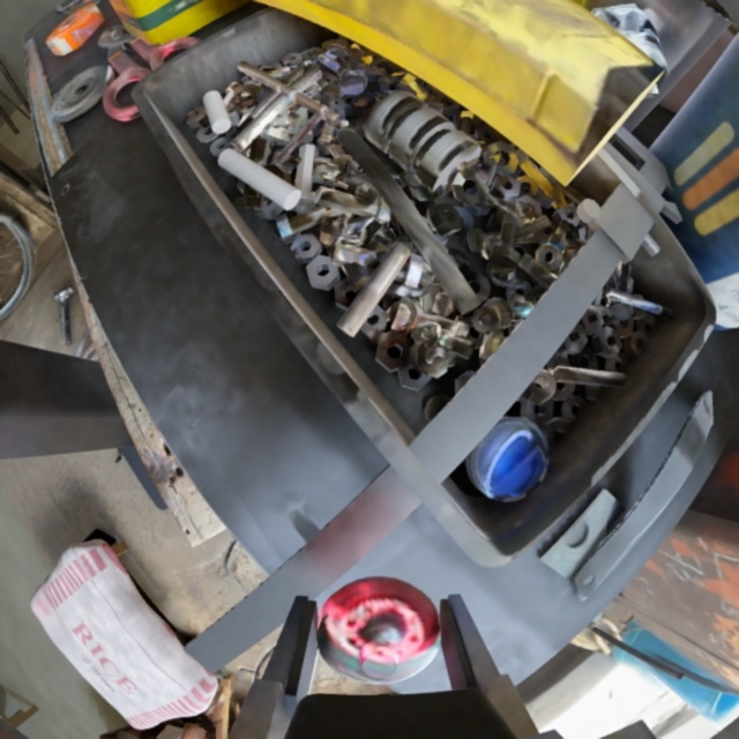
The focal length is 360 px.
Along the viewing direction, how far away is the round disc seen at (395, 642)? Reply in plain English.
Depth: 8.7 cm.
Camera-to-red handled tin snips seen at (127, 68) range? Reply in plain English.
21.2 cm, roughly.
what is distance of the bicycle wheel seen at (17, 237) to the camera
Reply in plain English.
I'd say 88.3 cm.
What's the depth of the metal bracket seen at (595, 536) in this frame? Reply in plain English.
The metal bracket seen at (595, 536) sits about 17.6 cm away.
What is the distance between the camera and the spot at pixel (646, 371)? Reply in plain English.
About 15.8 cm from the camera.
